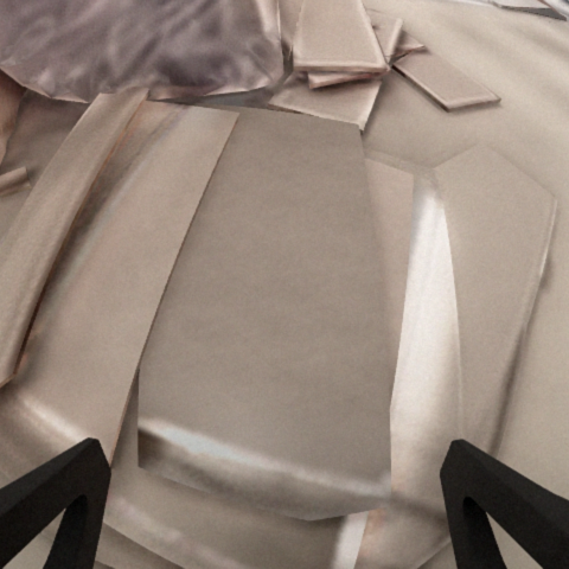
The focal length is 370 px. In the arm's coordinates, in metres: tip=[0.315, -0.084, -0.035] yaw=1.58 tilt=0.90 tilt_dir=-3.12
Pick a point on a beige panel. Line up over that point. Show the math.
Beige panel: pixel (301, 375)
Where the gripper would land: (276, 468)
Offset right in the image ~ 0.008 m
Offset up in the image ~ 0.030 m
Image right, in the arm's axes = (cos(yaw), sin(yaw)) = (cos(1.58), sin(1.58)) = (-0.009, 1.000)
Image up, in the arm's axes = (-sin(yaw), cos(yaw)) = (-1.000, -0.009)
Move = offset right * image right + offset up * image up = 0.008 * (-0.009, 1.000) + 0.030 * (-1.000, -0.009) = (-0.030, 0.008) m
Goal = tip + move = (0.315, -0.084) + (-0.030, 0.008) = (0.285, -0.076) m
Distance to move = sqrt((-0.030)**2 + 0.008**2) = 0.031 m
Lined up before moving (within 0.02 m)? 0.031 >= 0.02, so no
